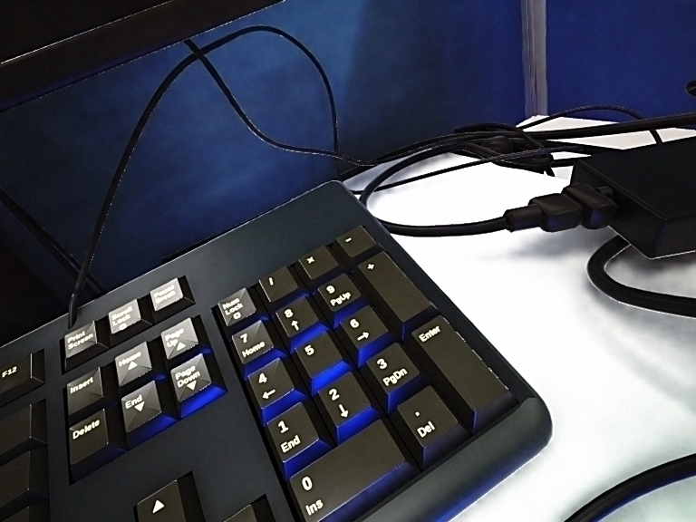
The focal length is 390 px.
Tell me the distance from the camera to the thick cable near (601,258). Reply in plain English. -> Looks like 16.2 centimetres.
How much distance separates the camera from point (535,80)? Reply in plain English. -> The camera is 42.9 centimetres from point (535,80).
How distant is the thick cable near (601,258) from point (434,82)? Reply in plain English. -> That's roughly 27.4 centimetres.
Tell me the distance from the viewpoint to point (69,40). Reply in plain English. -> Point (69,40) sits about 12.1 centimetres away.
